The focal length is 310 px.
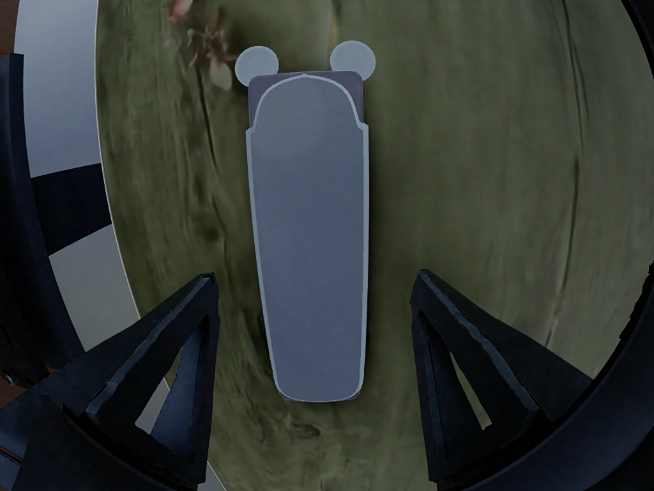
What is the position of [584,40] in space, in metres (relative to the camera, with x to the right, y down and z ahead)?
(0.134, -0.107, 0.099)

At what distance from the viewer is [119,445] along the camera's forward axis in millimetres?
43

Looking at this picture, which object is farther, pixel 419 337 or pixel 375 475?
pixel 375 475

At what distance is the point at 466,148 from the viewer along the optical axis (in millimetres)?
122

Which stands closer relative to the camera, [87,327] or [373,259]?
[373,259]

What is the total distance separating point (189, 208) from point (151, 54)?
0.08 meters

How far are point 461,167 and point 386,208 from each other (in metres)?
0.04

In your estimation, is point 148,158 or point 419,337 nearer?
point 419,337

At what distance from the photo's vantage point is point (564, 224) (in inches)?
5.22

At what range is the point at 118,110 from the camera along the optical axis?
0.12 meters

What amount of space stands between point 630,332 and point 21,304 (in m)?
0.26

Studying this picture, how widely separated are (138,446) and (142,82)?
0.14m

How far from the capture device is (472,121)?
0.12m

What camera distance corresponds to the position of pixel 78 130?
79.0 centimetres

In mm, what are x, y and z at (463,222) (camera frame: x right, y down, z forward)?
(62, -11, 133)

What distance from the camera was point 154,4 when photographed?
0.10 m

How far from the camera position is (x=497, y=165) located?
0.12 meters
